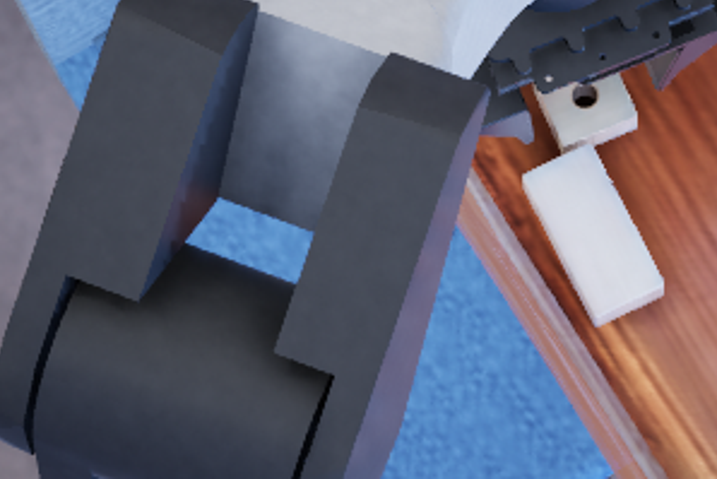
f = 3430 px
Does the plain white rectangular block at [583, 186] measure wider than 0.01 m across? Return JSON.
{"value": true}
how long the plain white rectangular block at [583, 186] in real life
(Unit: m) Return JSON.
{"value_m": 0.06}
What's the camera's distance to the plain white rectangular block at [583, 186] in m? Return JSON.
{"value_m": 1.27}
